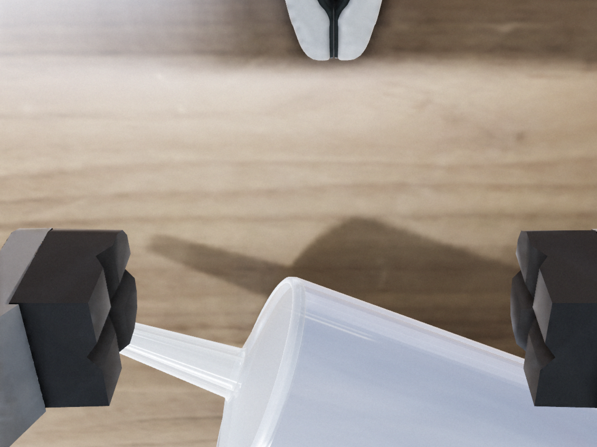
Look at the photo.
The along-axis distance from the fingertips to the spot at (493, 289) works out to 5.5 centimetres.
To reach the spot at (504, 253), the hand has to go right.
Right now, the spot at (357, 43) is 4.6 centimetres from the gripper tips.
In the wrist camera image, the vertical offset of the spot at (493, 289) from the gripper's pointing line is 5.3 centimetres down.
